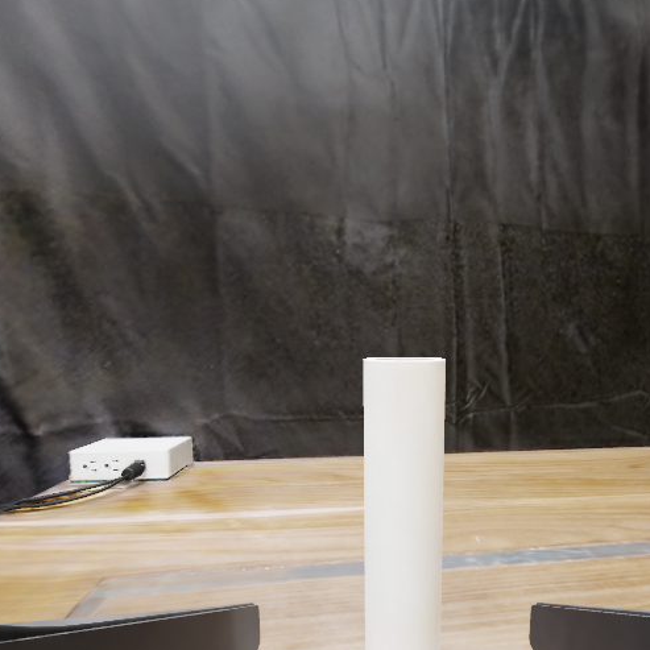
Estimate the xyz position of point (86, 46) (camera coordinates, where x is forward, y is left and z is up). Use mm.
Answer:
(582, 326, 383)

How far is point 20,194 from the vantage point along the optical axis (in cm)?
56.2

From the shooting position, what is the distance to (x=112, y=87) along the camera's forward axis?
1.879ft

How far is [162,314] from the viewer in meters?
0.532

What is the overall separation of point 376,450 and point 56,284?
0.618 metres

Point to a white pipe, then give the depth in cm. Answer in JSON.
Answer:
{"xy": [410, 418], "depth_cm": 7.9}

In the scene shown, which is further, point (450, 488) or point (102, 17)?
point (102, 17)

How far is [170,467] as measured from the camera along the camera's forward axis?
1.498 ft

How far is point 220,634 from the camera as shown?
5.4 cm

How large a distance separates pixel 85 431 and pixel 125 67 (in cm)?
56.7

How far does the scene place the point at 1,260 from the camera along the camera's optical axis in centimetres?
55.9

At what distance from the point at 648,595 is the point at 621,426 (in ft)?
1.512

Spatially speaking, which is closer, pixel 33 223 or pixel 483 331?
pixel 483 331

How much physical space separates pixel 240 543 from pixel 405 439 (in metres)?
0.299

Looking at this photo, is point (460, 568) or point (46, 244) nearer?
point (460, 568)

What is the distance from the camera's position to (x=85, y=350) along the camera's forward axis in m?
0.539

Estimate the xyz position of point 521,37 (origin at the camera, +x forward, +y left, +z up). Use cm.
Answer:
(55.6, -35.7, 47.9)

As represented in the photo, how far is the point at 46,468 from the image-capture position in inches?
21.00

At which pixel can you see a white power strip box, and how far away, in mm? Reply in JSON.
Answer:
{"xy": [95, 467], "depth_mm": 462}
